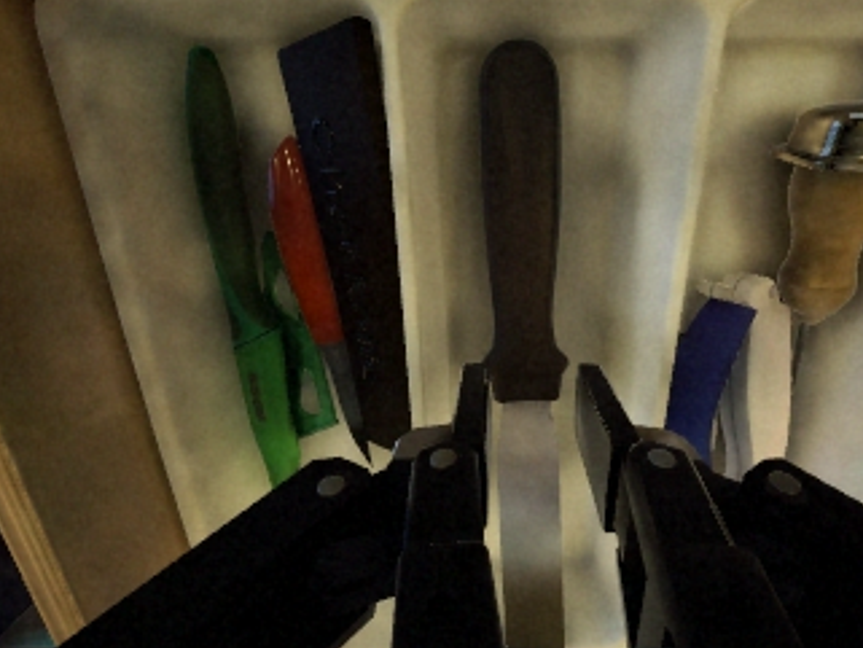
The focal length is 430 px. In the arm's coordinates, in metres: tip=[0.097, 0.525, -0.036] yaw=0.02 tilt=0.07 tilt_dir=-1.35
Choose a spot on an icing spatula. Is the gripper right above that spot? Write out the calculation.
Icing spatula: pixel (533, 380)
Spot straight below the gripper: (520, 330)
Gap right in the image ≈ 0.006 m
Gap up in the image ≈ -0.022 m
Image right, in the arm's axes = (cos(yaw), sin(yaw)) = (cos(0.02), sin(0.02)) = (1.000, 0.020)
Image up, in the arm's axes = (-sin(yaw), cos(yaw)) = (-0.020, 1.000)
Move = gap right × image right + gap up × image up = 0.006 × (1.000, 0.020) + (-0.022) × (-0.020, 1.000) = (0.006, -0.022) m
Target = tip + move = (0.097, 0.525) + (0.006, -0.022) = (0.103, 0.503) m
Length of the move = √(0.006² + (-0.022)²) = 0.023 m
Lined up (within 0.02 m)? 0.023 ≥ 0.02, so no
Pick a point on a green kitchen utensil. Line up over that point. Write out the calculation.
Green kitchen utensil: pixel (297, 348)
Spot straight below the gripper: (520, 330)
Gap right in the image ≈ -0.099 m
Gap up in the image ≈ -0.022 m
Image right, in the arm's axes = (cos(yaw), sin(yaw)) = (cos(0.02), sin(0.02)) = (1.000, 0.020)
Image up, in the arm's axes = (-sin(yaw), cos(yaw)) = (-0.020, 1.000)
Move = gap right × image right + gap up × image up = -0.099 × (1.000, 0.020) + (-0.022) × (-0.020, 1.000) = (-0.099, -0.024) m
Target = tip + move = (0.097, 0.525) + (-0.099, -0.024) = (-0.002, 0.501) m
Length of the move = √((-0.099)² + (-0.024)²) = 0.102 m
Lined up before moving (within 0.02 m)? 0.102 ≥ 0.02, so no
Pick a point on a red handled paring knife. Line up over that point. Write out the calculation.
Red handled paring knife: pixel (294, 229)
Spot straight below the gripper: (520, 330)
Gap right in the image ≈ -0.090 m
Gap up in the image ≈ 0.034 m
Image right, in the arm's axes = (cos(yaw), sin(yaw)) = (cos(0.02), sin(0.02)) = (1.000, 0.020)
Image up, in the arm's axes = (-sin(yaw), cos(yaw)) = (-0.020, 1.000)
Move = gap right × image right + gap up × image up = -0.090 × (1.000, 0.020) + 0.034 × (-0.020, 1.000) = (-0.091, 0.032) m
Target = tip + move = (0.097, 0.525) + (-0.091, 0.032) = (0.006, 0.557) m
Length of the move = √((-0.091)² + 0.032²) = 0.096 m
Lined up before moving (within 0.02 m)? 0.096 ≥ 0.02, so no
